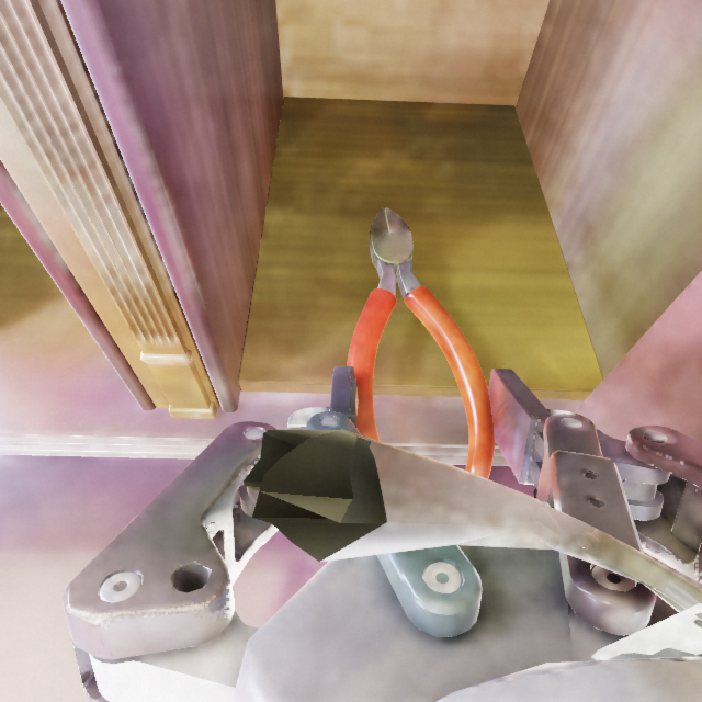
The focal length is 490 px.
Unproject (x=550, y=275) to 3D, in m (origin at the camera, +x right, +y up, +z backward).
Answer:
(0.105, 0.040, -0.258)

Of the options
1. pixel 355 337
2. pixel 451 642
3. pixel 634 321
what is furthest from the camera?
pixel 634 321

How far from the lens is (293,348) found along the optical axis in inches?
8.93

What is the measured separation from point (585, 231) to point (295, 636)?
0.24 metres

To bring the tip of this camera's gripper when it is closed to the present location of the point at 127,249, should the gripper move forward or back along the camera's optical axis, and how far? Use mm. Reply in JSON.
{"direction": "back", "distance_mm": 39}

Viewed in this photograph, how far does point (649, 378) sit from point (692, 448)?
0.06 metres

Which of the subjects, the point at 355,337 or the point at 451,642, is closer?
the point at 451,642

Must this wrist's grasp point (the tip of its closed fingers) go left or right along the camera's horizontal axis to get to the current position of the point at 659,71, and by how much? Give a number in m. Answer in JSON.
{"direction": "right", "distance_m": 0.096}

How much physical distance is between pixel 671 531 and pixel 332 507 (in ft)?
0.44

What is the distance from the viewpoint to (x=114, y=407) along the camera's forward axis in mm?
216

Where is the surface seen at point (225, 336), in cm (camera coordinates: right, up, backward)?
(-4.9, 0.6, -19.1)

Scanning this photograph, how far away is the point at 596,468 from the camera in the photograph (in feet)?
0.32

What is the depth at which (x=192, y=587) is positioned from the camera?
0.263 ft

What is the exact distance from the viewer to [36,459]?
0.21 m

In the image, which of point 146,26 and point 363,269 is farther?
point 363,269

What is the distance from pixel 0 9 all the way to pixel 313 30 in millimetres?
272

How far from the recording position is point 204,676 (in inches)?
2.75

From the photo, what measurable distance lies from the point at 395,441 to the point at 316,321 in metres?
0.07

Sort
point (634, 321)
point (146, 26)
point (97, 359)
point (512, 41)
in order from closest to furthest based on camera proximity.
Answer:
point (146, 26), point (634, 321), point (97, 359), point (512, 41)

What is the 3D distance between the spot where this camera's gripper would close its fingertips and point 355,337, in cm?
3.0

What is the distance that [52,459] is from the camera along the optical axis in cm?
20.8

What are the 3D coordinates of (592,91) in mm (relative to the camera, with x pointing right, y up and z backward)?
(119, 128, -241)

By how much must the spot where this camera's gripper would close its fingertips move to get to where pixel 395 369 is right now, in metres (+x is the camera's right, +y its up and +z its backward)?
(-0.004, 0.006, -0.050)

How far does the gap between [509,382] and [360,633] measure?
102mm

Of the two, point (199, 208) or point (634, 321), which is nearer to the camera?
point (199, 208)

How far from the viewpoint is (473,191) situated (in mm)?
296

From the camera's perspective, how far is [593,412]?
0.20 metres
